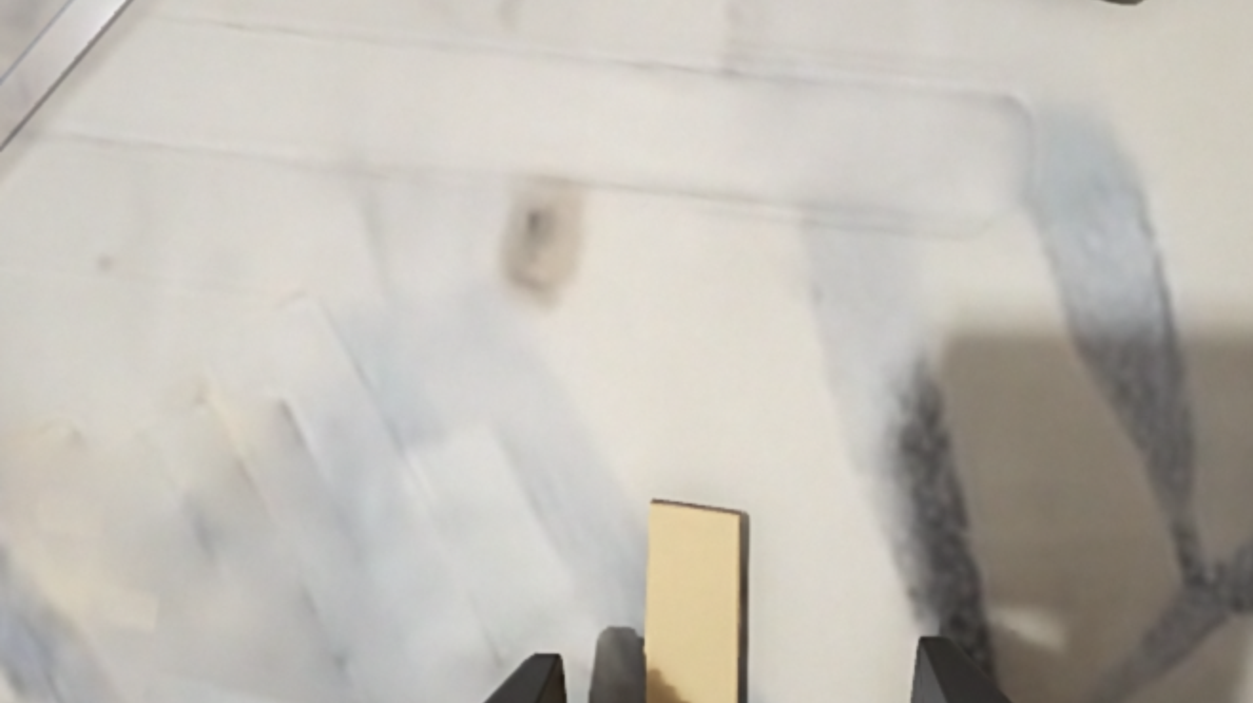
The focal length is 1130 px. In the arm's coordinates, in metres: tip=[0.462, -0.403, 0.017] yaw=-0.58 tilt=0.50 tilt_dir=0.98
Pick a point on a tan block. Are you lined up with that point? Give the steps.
Tan block: at (693, 595)
Spot straight below the gripper: (738, 661)
Offset right in the image ~ -0.005 m
Offset up in the image ~ 0.008 m
Image right, in the arm's axes = (cos(yaw), sin(yaw)) = (cos(-0.58), sin(-0.58)) = (0.836, -0.548)
Image up, in the arm's axes = (-sin(yaw), cos(yaw)) = (0.548, 0.836)
Move = offset right * image right + offset up * image up = -0.005 * (0.836, -0.548) + 0.008 * (0.548, 0.836) = (0.000, 0.009) m
Target = tip + move = (0.462, -0.403) + (0.000, 0.009) = (0.462, -0.394) m
Distance to move = sqrt(0.000**2 + 0.009**2) = 0.009 m
Lined up (within 0.02 m)? 0.009 < 0.02, so yes
